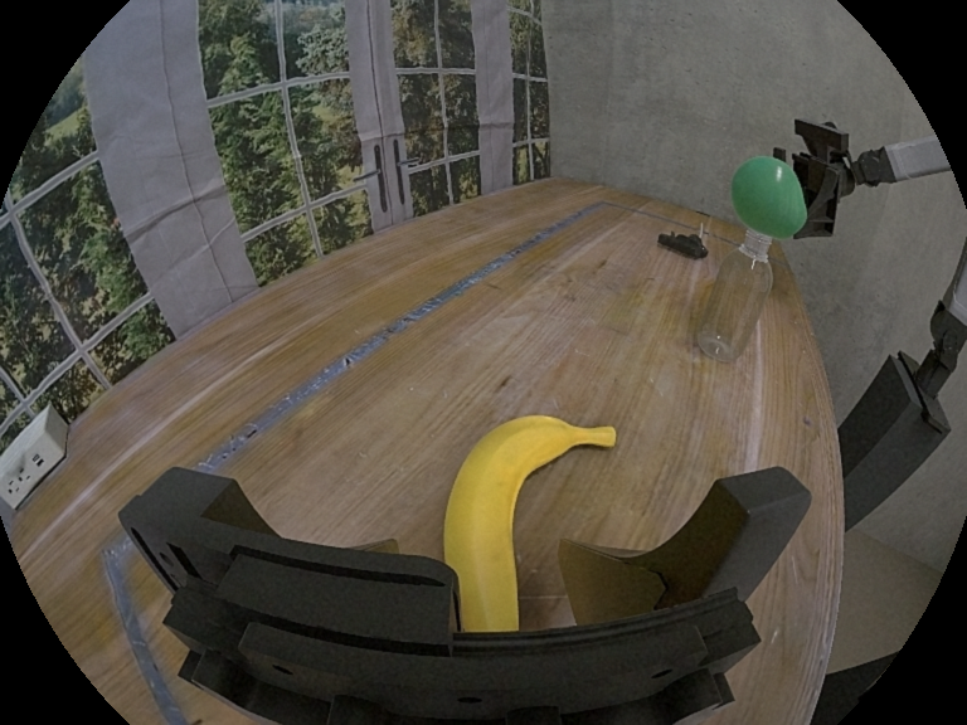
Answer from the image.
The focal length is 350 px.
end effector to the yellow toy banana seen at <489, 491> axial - 3.8 centimetres.
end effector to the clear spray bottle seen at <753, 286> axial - 14.4 centimetres.
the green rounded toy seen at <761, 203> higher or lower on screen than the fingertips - Higher.
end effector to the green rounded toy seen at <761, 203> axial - 11.9 centimetres.
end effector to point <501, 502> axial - 3.4 centimetres.
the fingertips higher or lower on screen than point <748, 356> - Lower.
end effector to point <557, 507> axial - 5.4 centimetres.
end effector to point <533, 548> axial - 2.9 centimetres.
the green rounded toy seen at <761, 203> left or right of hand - Right.
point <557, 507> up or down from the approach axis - Down.
